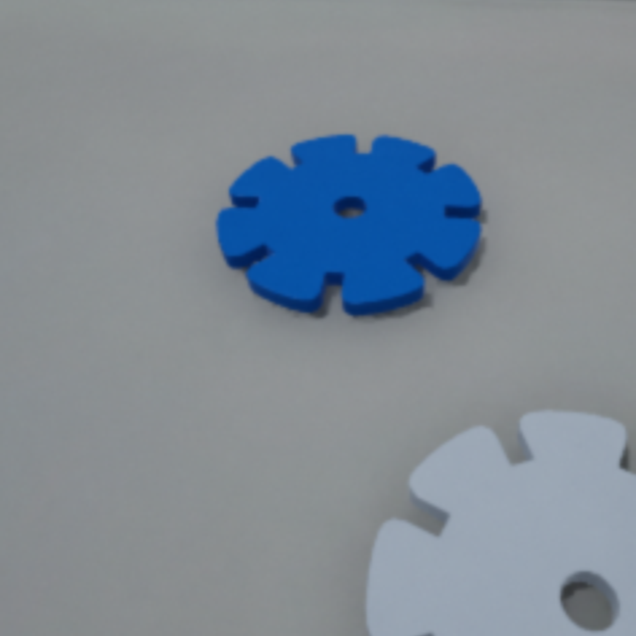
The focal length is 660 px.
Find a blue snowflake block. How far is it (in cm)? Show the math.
Position in the image: (410, 230)
Edge pixels: (215, 225), (479, 225)
Size in pixels = 479 - 215 = 264 px
True size ≈ 3.2 cm
Depth = focal length * true size / size in pixels = 660 * 3.2 / 264 = 8.0 cm
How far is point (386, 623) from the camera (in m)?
0.049
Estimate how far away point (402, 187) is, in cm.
8.6
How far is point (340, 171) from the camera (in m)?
0.089
